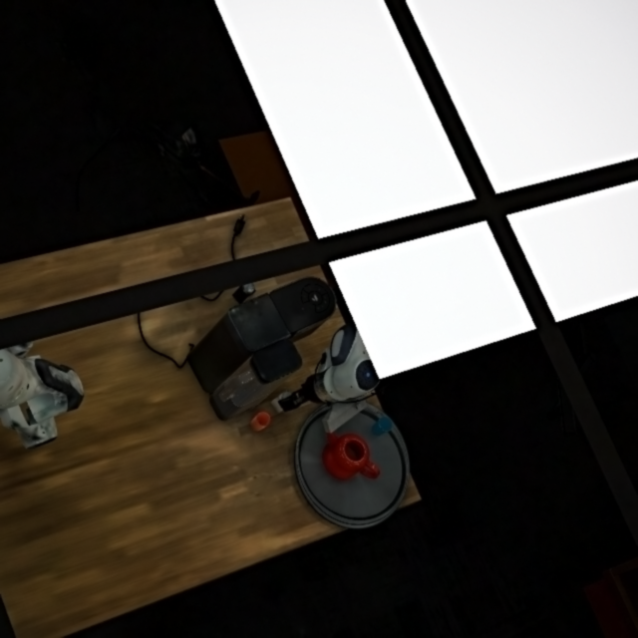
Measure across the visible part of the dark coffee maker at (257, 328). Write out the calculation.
Real size ≈ 41.4 cm
Endpoints: (191, 368), (329, 286)
Size in the image = sqrt((329 - 191)^2 + (368 - 286)^2) = 161 px
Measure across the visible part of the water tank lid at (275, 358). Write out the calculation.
Real size ≈ 7.9 cm
Endpoints: (269, 346), (284, 376)
Size in the image = sqrt((284 - 269)^2 + (376 - 346)^2) = 34 px
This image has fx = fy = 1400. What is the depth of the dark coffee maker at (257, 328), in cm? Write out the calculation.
Distance = focal length * real size / size in the image = 1400 * 41.4 / 161 = 360.0 cm
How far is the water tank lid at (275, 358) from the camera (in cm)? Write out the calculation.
Distance = focal length * real size / size in the image = 1400 * 7.9 / 34 = 325.3 cm
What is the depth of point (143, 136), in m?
4.655
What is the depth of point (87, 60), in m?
4.676
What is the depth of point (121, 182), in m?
4.554
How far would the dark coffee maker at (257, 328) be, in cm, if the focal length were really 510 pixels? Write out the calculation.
Distance = focal length * real size / size in the image = 510 * 41.4 / 161 = 131.1 cm
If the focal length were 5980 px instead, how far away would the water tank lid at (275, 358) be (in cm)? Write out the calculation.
Distance = focal length * real size / size in the image = 5980 * 7.9 / 34 = 1389.5 cm
